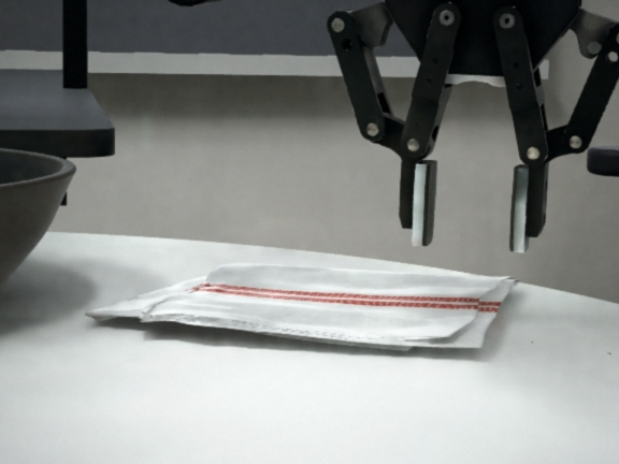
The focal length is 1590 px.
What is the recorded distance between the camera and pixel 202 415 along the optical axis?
1.716 feet

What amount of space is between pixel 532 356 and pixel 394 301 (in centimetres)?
10.0

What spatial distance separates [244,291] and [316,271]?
7.5cm

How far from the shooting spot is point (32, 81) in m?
1.85

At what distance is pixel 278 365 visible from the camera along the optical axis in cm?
59.9

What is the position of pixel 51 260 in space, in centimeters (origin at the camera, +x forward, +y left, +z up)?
(85.0, 13.8, -1.5)

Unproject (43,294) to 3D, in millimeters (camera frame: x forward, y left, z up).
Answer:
(745, 124, -29)

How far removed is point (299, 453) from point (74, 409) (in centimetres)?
9.0

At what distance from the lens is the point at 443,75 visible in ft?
2.23

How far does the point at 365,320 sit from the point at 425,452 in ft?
0.62

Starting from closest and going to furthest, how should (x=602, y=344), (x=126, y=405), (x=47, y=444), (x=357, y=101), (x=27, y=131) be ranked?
(x=47, y=444), (x=126, y=405), (x=602, y=344), (x=357, y=101), (x=27, y=131)

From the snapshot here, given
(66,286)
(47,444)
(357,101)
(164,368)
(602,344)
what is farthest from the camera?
(66,286)

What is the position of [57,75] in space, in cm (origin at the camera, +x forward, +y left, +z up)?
(202.0, 31.9, 19.8)

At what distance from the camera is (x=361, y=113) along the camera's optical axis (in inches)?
27.34

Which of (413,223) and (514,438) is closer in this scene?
(514,438)

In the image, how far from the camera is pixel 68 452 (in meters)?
0.48

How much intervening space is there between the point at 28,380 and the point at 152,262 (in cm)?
28.1

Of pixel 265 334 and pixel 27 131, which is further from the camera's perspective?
pixel 27 131

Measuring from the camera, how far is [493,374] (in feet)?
1.93

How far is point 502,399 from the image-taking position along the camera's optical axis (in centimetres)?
55.1

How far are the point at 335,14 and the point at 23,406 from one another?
0.806 feet

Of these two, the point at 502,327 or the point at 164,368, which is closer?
the point at 164,368

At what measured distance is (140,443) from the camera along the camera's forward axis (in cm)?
48.8
